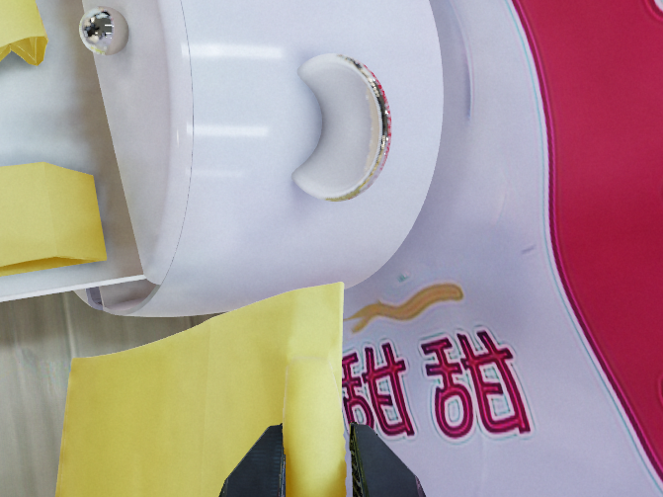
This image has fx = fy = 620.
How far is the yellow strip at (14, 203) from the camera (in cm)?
32.4
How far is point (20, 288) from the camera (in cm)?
32.1
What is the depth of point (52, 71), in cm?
36.7
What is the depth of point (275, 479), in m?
0.088
